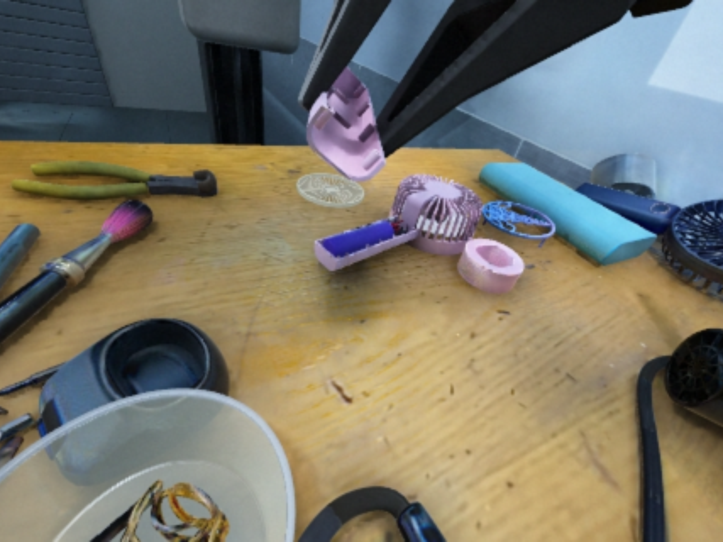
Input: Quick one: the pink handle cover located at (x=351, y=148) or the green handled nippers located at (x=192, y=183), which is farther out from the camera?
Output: green handled nippers
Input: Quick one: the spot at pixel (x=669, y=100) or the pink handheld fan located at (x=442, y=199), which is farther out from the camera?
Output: spot at pixel (x=669, y=100)
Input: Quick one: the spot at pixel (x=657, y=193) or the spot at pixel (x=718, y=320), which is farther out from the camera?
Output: spot at pixel (x=657, y=193)
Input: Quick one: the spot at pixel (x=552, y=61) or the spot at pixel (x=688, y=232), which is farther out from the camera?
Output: spot at pixel (x=552, y=61)
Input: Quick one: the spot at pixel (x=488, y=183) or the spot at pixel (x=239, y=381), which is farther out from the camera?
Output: spot at pixel (x=488, y=183)
